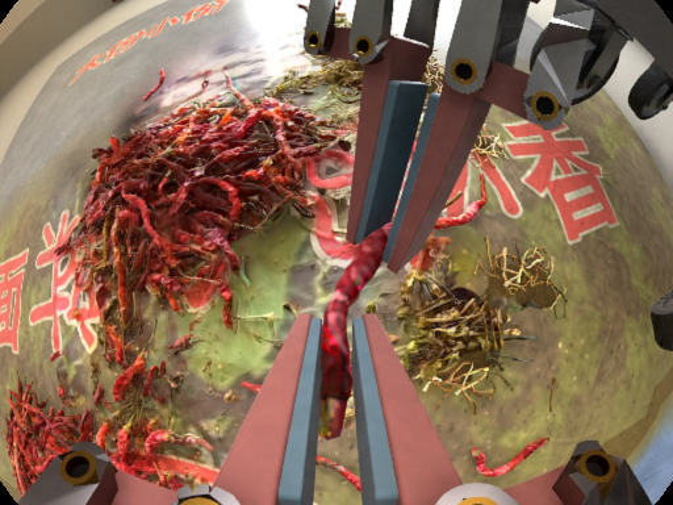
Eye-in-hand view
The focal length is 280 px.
The estimated depth of the surface at (59, 397) from the camera is 19 cm.
From the lens, the surface at (362, 170) is about 9 cm away.
The distance from the camera to the surface at (287, 124) is 29 cm.
From where the picture was taken, the surface at (563, 297) is about 23 cm away.
Of the surface at (601, 172) and the surface at (439, 38), the one sitting further away is the surface at (439, 38).
The surface at (483, 188) lies at roughly 26 cm from the camera.
The 3D distance between the surface at (287, 124) and the surface at (439, 38) comes to 36 cm.
